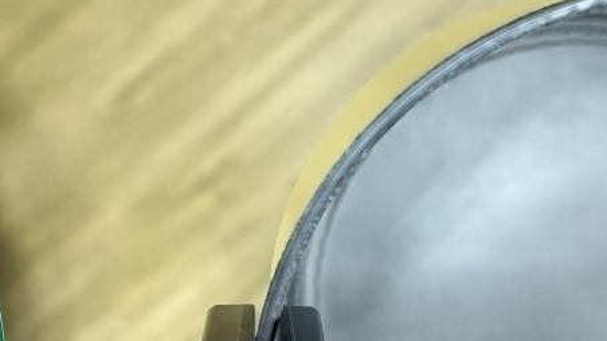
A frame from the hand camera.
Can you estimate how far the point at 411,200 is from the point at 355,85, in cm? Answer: 6.9 centimeters
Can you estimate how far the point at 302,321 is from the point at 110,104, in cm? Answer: 12.4 centimeters
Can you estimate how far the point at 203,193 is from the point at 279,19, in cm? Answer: 4.9 centimeters
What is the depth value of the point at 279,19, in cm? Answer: 24.8 centimeters
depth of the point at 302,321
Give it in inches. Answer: 5.7 inches
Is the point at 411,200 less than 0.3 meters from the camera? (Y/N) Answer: Y
